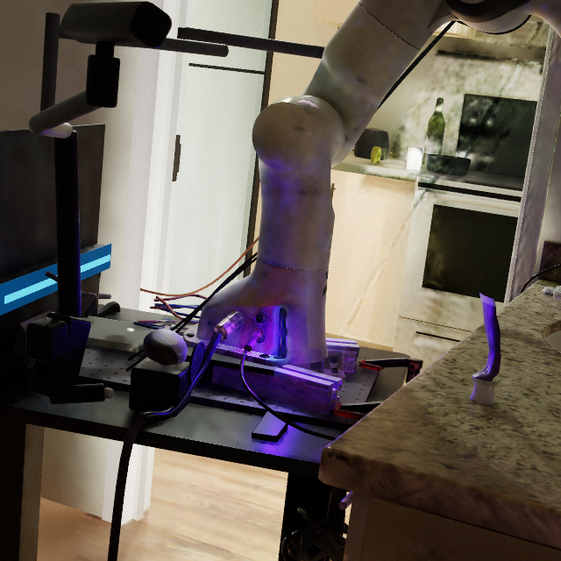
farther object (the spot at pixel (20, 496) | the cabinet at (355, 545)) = The spot at pixel (20, 496).
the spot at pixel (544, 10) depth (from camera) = 1.28 m.
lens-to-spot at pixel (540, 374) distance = 1.34 m.
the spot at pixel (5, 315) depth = 1.43 m.
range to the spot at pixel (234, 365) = 1.44 m.
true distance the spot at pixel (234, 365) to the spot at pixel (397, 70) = 0.48 m.
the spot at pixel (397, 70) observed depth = 1.39 m.
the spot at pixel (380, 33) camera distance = 1.35 m.
